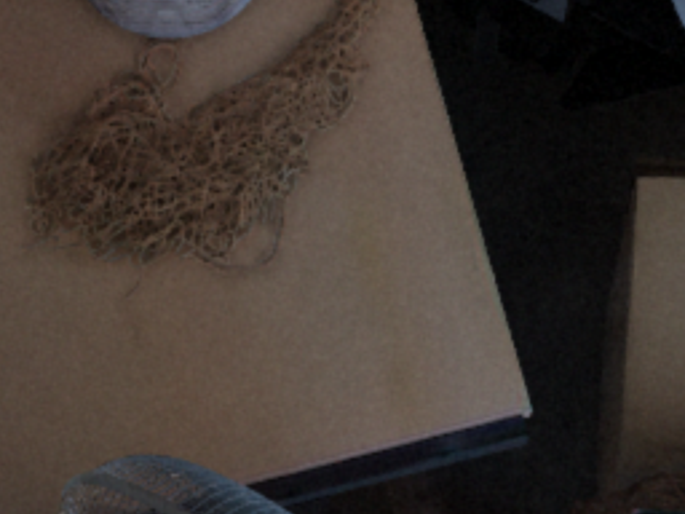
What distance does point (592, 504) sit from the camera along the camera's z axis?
4.538 m

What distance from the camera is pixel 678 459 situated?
14.997ft

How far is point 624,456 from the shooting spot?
179.98 inches

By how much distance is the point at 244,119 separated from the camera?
14.555 ft

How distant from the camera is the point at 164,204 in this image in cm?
440.6

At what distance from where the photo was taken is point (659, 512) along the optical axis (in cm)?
436.8
